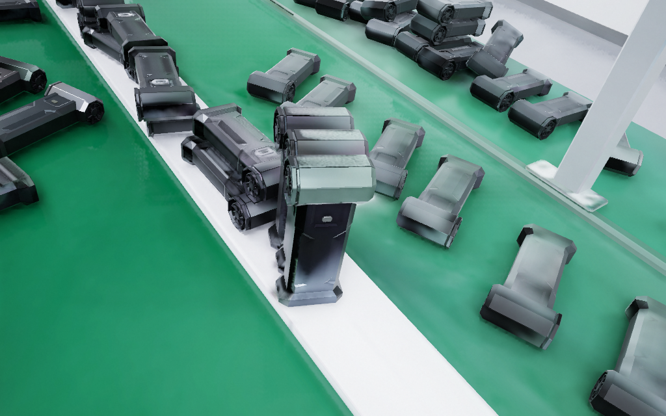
Q1. How far back from the lens is the spot at (314, 296)? Report lengths in inches. Format: JSON
A1. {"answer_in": 18}

Q2. Can you measure the dark grey appliance located at (484, 86) to the spot at (314, 296)? Report lengths in inches. Format: JSON
A2. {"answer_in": 22}

Q3. Work out whether the spot at (26, 272) or the spot at (431, 114) is the more distant one. Format: JSON
A3. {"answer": "spot at (431, 114)"}

Q4. What's the camera's distance to the dark grey appliance located at (484, 86)? Report lengths in inches. Format: JSON
A4. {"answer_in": 34}

Q5. How much farther away does the spot at (376, 1) sit than the spot at (338, 158)? Report lengths in inches. Format: JSON
A5. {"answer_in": 24}

Q6. Looking at this photo, is the spot at (365, 309) farther from the camera than the spot at (416, 253)? Format: JSON
A6. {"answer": false}

